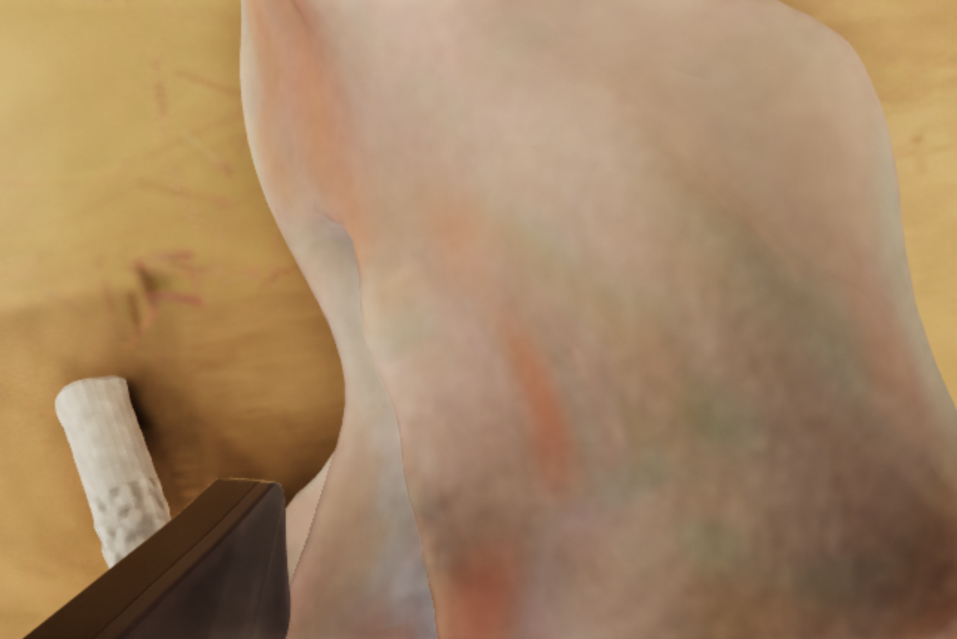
Work out whether, in its camera frame, the gripper shifts up or down to point straight at pixel [8, 30].
Answer:
up
The white rope: still ahead of the fingertips after they advance 0.6 in in the direction they face?
Answer:
yes
Is the white rope leftward or rightward of the gripper?
Answer:
left
How far does the TCP still need to travel forward to reach the level of pixel [82, 64]?
Answer:
1.9 in
How far away from the viewer does pixel [607, 8] sit?
Answer:
3.7 in
Which way should you move, and how far in each direction, so you point directly at pixel [82, 64]?
Answer:
left: 3.9 in and up: 2.8 in
What's the approach distance from the fingertips to pixel [8, 30]?
Answer:
1.9 in
How far above or below the gripper's pointing line is pixel [607, 8] in the wrist camera image?
Answer:
up: 2.7 in
